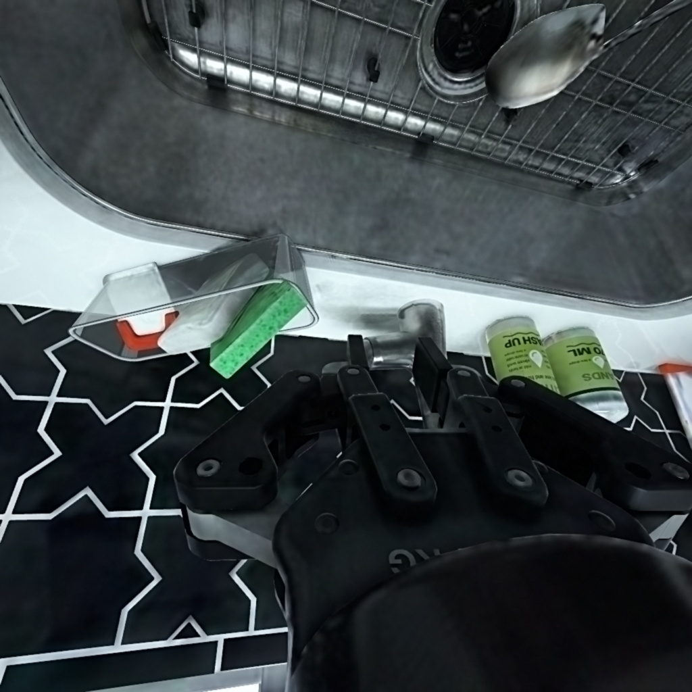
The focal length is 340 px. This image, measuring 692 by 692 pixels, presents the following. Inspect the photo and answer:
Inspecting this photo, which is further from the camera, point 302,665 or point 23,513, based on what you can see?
point 23,513

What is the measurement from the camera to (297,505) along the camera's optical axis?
7.5cm

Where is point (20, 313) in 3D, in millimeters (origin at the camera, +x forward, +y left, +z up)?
(370, 359, 36)

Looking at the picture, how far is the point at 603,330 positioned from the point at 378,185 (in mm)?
364

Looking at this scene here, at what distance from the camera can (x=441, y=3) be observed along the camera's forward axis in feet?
1.14

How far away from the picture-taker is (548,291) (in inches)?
16.42

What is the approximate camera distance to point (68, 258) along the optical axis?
1.025 feet

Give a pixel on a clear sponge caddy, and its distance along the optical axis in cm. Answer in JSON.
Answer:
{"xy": [252, 260], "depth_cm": 27.6}

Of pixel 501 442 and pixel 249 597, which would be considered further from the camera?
pixel 249 597

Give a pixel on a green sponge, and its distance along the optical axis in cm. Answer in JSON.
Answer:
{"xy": [263, 307], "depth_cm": 23.2}

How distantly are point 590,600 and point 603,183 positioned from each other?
0.67 metres

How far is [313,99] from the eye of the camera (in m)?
0.40

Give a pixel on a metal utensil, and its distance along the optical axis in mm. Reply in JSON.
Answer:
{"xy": [542, 53], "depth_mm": 359}

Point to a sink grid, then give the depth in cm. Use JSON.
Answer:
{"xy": [372, 65], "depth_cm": 37.5}

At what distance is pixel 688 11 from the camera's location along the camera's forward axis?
0.35 m

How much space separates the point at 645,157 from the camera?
0.48m

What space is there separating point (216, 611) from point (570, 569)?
364 millimetres

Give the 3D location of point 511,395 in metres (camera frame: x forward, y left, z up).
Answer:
(0.122, -0.060, -0.018)

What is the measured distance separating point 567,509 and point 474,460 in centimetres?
2.2

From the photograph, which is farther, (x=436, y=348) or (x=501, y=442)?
(x=436, y=348)

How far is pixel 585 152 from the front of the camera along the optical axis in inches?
18.87
